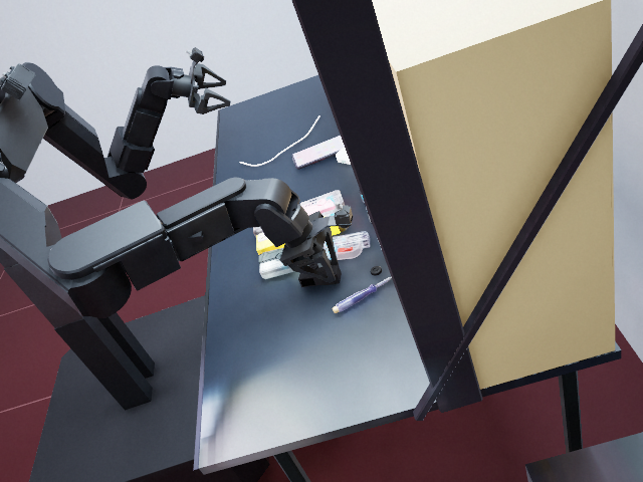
Q1. Distance of the surface at (447, 19) from the lens?
A: 51.0 inches
B: 23.1 inches
C: 15.6 inches
D: 34.3 inches
A1. B: 23.1 inches

Q2. Depth to the screwdriver located at (372, 287), please.
A: 40.1 inches
B: 24.7 inches
A2. A: 40.1 inches

Q3. Can you tell if the surface at (599, 288) is closer to the camera than the surface at (311, 128)?
A: No
B: Yes
A3. B: Yes

Q4. hey which is further back, the surface at (72, 253) or the surface at (436, 41)
A: the surface at (72, 253)
B: the surface at (436, 41)
A4. A: the surface at (72, 253)

Q5. Find the distance between the surface at (457, 290) and the camera.
A: 27.8 inches
B: 46.1 inches
A5. A: 27.8 inches

Q6. distance from camera to the surface at (55, 302)?
A: 100.9 inches
B: 56.5 inches
A6. B: 56.5 inches

Q7. How far is the screwdriver located at (372, 287) located from the surface at (72, 253)?
A: 11.2 inches
B: 18.7 inches
A7. B: 18.7 inches

